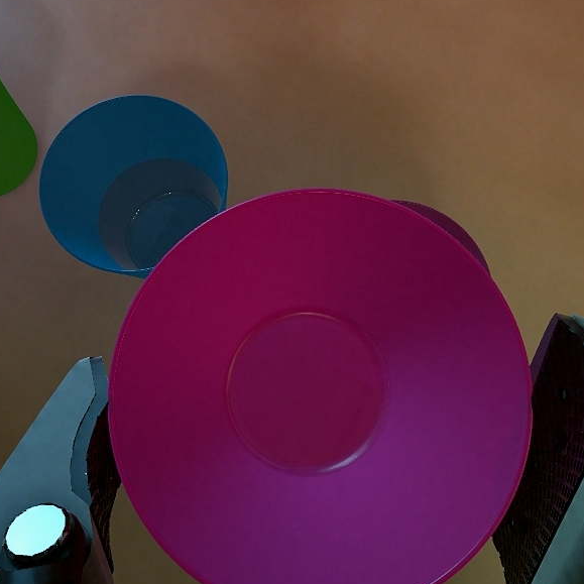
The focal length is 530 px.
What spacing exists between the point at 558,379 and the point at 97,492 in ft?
0.266

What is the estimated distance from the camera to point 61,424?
0.092 m

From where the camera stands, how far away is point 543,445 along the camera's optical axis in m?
0.095

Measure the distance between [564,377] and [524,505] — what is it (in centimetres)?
3.1

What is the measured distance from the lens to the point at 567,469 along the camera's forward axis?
84 mm

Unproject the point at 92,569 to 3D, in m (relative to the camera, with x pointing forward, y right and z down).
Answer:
(0.072, -0.027, 0.038)

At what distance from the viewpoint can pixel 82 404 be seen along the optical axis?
96mm

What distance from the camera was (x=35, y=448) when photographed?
8.8 centimetres

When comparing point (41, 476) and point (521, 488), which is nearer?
point (41, 476)

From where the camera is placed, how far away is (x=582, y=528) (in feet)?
0.228

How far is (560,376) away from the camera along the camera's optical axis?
89 mm

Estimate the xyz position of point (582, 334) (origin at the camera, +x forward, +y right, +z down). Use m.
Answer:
(0.084, 0.046, 0.007)

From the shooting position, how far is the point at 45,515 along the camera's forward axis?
68mm

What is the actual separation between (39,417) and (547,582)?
87mm

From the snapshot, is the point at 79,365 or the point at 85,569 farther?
the point at 79,365

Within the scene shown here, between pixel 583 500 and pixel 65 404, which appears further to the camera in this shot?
pixel 65 404

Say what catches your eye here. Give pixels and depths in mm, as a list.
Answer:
- blue plastic cup (98, 161): 255 mm
- magenta plastic cup (309, 320): 184 mm

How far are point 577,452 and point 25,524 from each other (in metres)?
0.078
